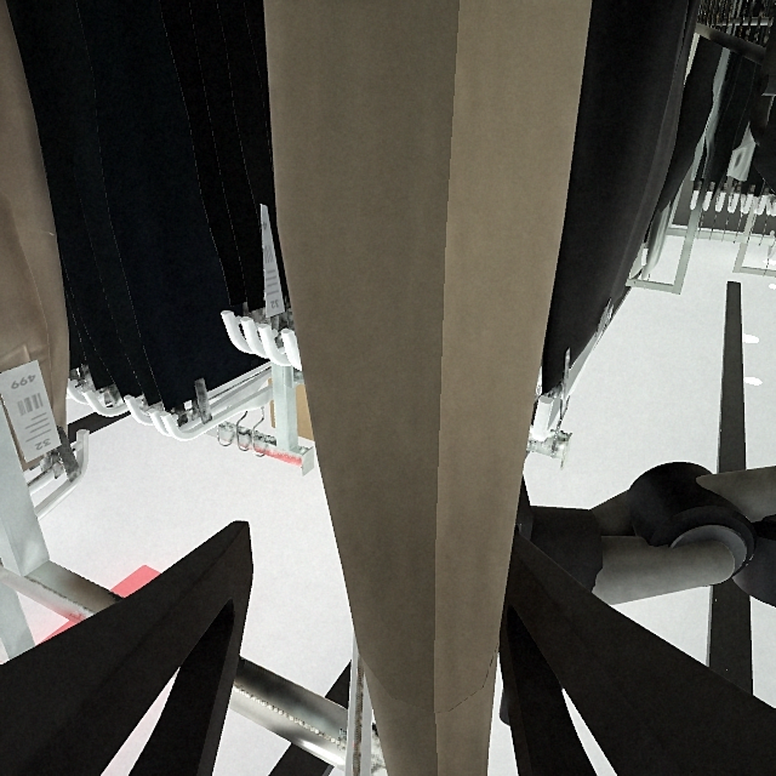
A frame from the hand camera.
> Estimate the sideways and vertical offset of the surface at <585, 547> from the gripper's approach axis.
Right by 0.117 meters, down by 0.149 meters
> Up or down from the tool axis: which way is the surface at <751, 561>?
Down
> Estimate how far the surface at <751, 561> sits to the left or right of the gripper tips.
Right by 0.212 meters
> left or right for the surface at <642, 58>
Right
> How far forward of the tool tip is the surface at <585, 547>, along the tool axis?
0.169 meters
